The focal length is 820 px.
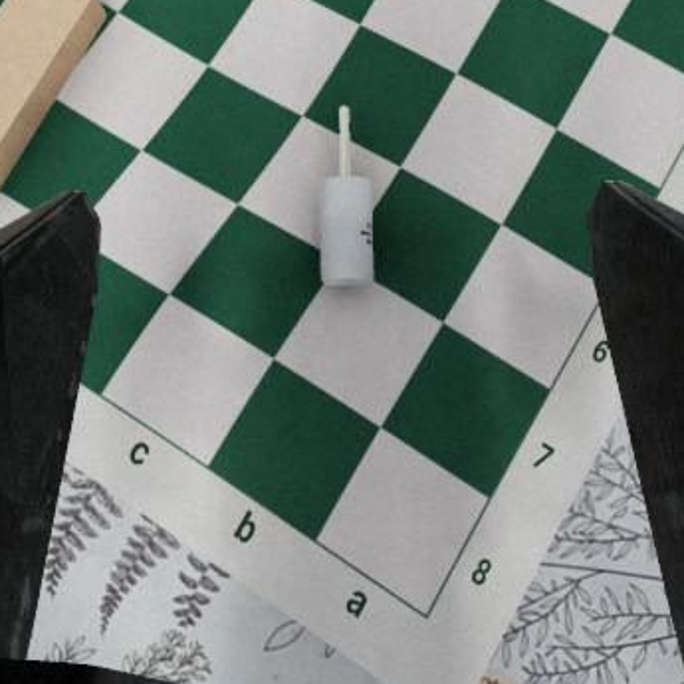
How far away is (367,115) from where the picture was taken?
26.1cm

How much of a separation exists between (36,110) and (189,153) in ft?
0.165

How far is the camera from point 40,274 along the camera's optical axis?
0.401 feet

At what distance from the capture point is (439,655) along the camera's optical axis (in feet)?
0.792

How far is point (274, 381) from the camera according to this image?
0.824 feet

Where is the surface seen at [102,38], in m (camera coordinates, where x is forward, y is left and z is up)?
(0.266, 0.081, 0.102)

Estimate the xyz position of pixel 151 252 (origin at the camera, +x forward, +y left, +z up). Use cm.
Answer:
(25.6, 6.0, 2.8)

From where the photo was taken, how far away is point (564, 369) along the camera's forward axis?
0.250 meters

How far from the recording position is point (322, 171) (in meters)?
0.259

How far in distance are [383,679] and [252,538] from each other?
0.170 feet

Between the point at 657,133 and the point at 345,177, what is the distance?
10.3 cm

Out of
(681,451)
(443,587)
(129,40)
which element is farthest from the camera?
(129,40)

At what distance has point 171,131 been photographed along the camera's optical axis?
0.261m

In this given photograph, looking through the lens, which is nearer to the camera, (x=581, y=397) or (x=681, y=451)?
(x=681, y=451)

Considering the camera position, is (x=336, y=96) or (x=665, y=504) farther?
(x=336, y=96)

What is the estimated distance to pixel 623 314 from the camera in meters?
0.133

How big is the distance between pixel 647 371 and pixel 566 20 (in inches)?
7.00
